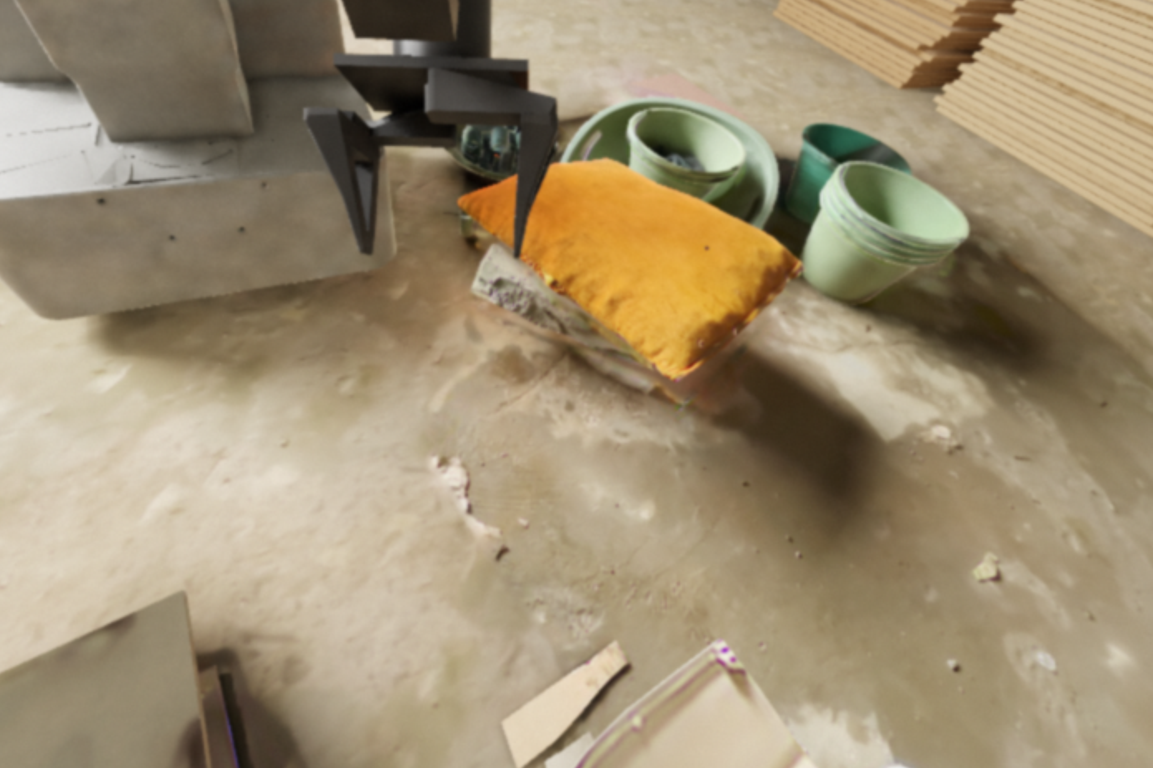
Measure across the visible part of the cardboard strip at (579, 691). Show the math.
Physical size ≈ 15.0 cm
Endpoints: (509, 746), (624, 657)
Size in pixels = sqrt((624 - 509)^2 + (746 - 657)^2) = 145 px
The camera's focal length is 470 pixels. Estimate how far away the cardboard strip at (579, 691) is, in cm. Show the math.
Depth = focal length * physical size / size in pixels = 470 * 15.0 / 145 = 48.6 cm
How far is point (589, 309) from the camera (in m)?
0.604
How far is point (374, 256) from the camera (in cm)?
76.5
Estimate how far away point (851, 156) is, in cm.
118.6
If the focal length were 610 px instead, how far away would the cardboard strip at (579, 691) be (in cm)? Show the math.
Depth = focal length * physical size / size in pixels = 610 * 15.0 / 145 = 63.1 cm
